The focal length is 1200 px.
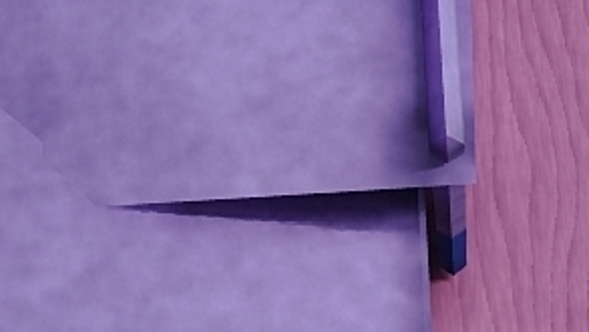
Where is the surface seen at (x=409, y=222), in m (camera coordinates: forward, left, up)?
(0.149, -0.014, -0.007)

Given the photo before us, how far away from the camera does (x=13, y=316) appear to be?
14.2 cm

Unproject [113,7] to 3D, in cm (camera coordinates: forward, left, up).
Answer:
(15.3, 2.3, 2.0)

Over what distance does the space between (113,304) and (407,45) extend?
46mm

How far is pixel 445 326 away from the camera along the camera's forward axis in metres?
0.177

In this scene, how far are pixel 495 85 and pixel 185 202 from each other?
0.232 feet

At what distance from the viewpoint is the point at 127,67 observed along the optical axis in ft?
0.491

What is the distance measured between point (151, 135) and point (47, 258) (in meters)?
0.019

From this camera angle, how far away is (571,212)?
0.193m

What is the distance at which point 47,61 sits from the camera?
15.3 centimetres

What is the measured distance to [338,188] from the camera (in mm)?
140

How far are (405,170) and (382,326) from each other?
0.020 meters

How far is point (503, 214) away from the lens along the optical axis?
18.9 cm

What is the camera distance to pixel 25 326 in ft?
0.466

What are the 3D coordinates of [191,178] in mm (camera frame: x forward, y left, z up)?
(144, 12, -1)

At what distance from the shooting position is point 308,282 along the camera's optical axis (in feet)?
0.478

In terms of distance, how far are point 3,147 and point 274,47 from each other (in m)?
0.035

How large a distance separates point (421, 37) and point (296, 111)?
17 millimetres
